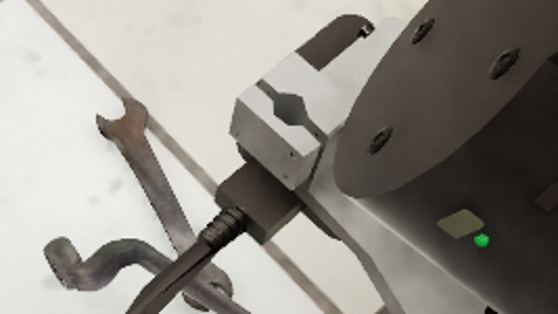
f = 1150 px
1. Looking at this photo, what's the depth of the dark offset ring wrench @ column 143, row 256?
0.410 meters or so.
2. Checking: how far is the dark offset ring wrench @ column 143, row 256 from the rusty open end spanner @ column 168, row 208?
Straight line: 0.082 meters.
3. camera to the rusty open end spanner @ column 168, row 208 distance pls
That's 0.491 meters.
